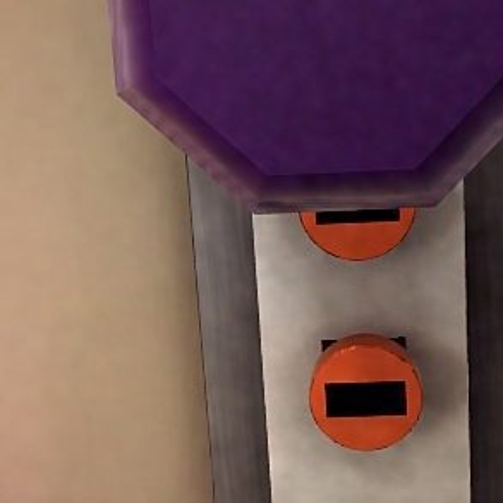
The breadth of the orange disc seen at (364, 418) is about 0.017 meters.
